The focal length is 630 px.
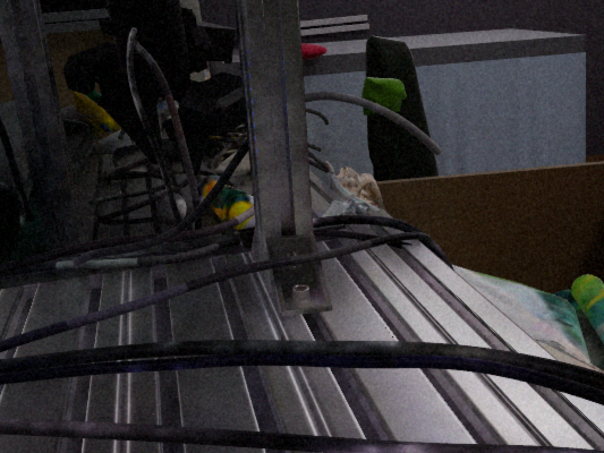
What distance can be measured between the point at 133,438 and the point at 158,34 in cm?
36.6

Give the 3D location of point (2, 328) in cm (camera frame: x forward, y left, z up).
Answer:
(35.8, 16.6, -5.7)

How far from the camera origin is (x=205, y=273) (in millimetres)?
410

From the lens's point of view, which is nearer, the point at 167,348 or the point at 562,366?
the point at 562,366

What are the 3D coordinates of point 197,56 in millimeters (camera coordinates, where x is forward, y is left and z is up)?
(539, 88, 145)

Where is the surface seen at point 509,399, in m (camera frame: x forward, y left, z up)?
(0.267, -0.088, -0.074)

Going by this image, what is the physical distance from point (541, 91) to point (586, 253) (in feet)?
3.58

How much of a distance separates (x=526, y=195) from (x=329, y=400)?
1.12 meters

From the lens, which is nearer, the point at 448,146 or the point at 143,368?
the point at 143,368

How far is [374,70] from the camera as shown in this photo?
1224mm

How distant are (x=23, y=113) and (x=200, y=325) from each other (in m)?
0.28

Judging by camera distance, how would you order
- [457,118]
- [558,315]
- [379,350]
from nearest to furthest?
[379,350], [558,315], [457,118]

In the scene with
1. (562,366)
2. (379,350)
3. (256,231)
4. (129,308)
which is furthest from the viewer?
(256,231)

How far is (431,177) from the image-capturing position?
127.0 centimetres

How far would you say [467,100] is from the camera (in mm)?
2219

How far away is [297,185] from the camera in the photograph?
1.179 ft

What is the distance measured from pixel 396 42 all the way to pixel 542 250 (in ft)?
1.78

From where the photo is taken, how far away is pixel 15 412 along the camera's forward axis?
284 mm

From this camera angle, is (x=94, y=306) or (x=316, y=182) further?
(x=316, y=182)

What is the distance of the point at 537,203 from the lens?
130.6 cm

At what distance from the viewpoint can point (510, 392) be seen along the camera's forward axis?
271 millimetres

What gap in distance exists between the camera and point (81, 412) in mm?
296

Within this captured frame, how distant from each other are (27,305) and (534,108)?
218.8cm
